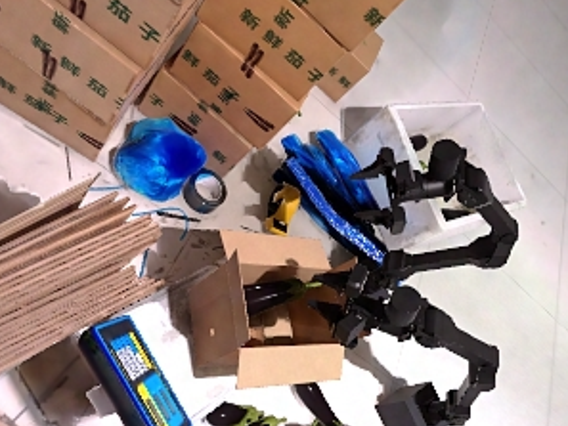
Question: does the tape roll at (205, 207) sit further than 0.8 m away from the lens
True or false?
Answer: true

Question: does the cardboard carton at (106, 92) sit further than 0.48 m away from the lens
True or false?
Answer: true

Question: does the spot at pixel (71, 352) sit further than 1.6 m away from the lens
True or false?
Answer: false

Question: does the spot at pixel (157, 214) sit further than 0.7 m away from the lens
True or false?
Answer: true

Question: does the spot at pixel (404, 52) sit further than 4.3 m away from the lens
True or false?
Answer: false

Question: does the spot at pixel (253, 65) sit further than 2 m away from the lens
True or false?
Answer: false

